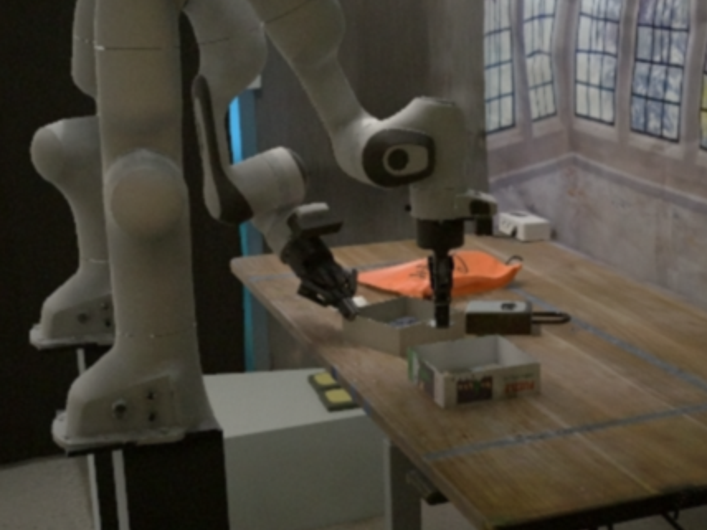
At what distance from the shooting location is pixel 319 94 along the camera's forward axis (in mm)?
1790

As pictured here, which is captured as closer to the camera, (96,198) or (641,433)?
(641,433)

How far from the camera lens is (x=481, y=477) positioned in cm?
148.8

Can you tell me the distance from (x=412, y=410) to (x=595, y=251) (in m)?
1.012

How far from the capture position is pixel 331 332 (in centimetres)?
213.2

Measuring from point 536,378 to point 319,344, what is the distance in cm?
44.9

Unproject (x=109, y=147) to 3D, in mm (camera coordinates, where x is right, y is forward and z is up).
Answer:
(-332, 1657, 160)

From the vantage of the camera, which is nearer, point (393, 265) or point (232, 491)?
point (393, 265)

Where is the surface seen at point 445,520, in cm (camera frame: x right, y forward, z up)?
(25.6, 333.2, -71.6)

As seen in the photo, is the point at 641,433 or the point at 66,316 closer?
the point at 641,433

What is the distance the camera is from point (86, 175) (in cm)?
205.5

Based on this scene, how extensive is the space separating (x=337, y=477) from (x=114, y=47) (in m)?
1.963

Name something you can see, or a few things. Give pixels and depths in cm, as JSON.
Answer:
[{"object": "orange drawstring bag", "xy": [474, 266], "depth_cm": 241.8}, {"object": "puzzle box", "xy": [501, 357], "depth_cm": 189.6}]

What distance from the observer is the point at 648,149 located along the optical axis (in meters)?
2.299

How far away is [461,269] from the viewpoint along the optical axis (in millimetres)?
2404

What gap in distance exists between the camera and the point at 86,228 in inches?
83.08

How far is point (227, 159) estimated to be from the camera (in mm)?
2029

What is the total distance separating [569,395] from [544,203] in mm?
1137
